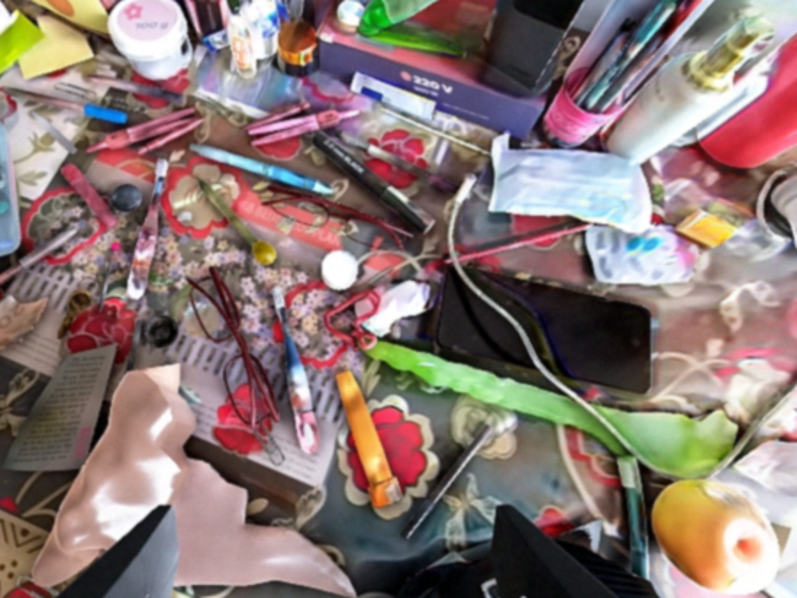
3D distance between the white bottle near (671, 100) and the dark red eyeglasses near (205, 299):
40.1 cm
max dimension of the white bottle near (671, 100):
11.3 cm
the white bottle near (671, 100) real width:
5.0 cm
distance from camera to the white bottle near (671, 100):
38.3 cm
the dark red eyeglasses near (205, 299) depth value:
41.5 cm
